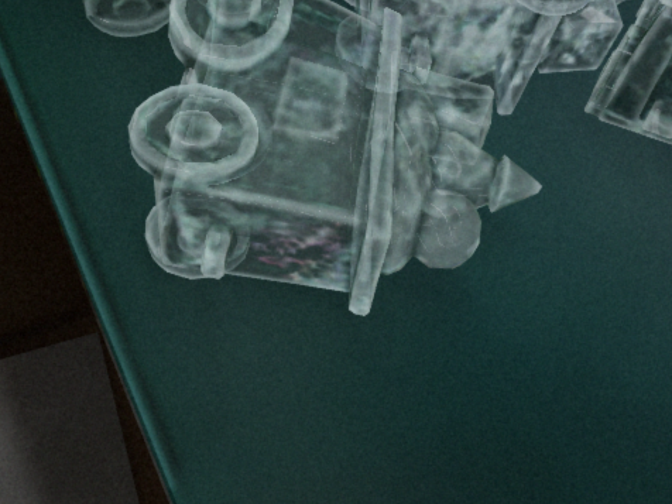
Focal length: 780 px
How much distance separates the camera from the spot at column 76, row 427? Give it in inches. From the viewpoint of this photo, the spot at column 76, row 427 is 25.5 inches away.
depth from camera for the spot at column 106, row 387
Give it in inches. In this image, the depth of the spot at column 106, row 387 is roughly 26.3 inches.
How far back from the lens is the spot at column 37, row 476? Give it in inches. From the viewpoint of this photo, the spot at column 37, row 476 is 24.5 inches away.
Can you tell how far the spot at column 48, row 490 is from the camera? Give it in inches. The scene depth at the spot at column 48, row 490 is 24.3 inches.
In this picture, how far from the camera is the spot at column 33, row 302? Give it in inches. The spot at column 33, row 302 appears at a camera distance of 26.0 inches.
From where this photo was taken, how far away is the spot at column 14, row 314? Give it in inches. The spot at column 14, row 314 is at a depth of 26.0 inches.
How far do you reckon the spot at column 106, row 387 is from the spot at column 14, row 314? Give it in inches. Taking depth into account, the spot at column 106, row 387 and the spot at column 14, row 314 are 3.9 inches apart.
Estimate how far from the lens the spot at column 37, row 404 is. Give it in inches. The spot at column 37, row 404 lies at roughly 25.7 inches from the camera.
